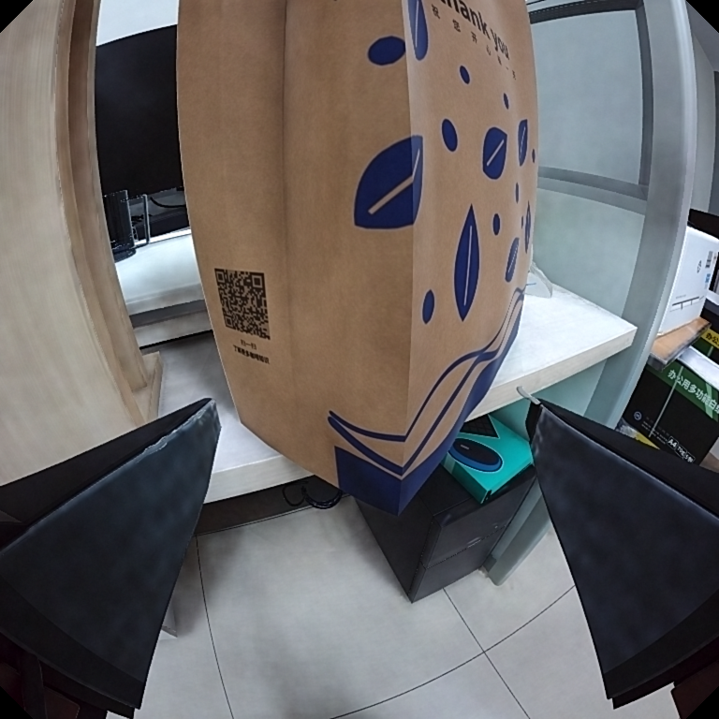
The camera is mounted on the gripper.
<question>Work out how far left or right the brown paper bag at [383, 356] is from the claw. Give it in centimetres.</question>
<answer>0.3 right</answer>
<question>Work out how far left or right the surface at [683, 164] is from the claw. Give it in centimetres.</question>
<answer>33.2 right</answer>
<question>Work out how far left or right the surface at [510, 401] is from the claw. Give it in centimetres.</question>
<answer>11.3 right</answer>
<question>Work out how far left or right the surface at [95, 185] is from the claw. Give it in centimetres.</question>
<answer>15.8 left</answer>
<question>Approach-axis distance from fingertips to the brown paper bag at [383, 356], please. Give it in centimetres. Digits only.</question>
<answer>2.3</answer>
<question>Tell me the along-axis distance from the gripper's tips to the surface at [95, 185]. Give it in centimetres. Digits only.</question>
<answer>9.7</answer>
<question>how far do I still have to push forward to be even with the surface at [510, 401]
Give it in centimetres. Digits only.</question>
<answer>14.0</answer>
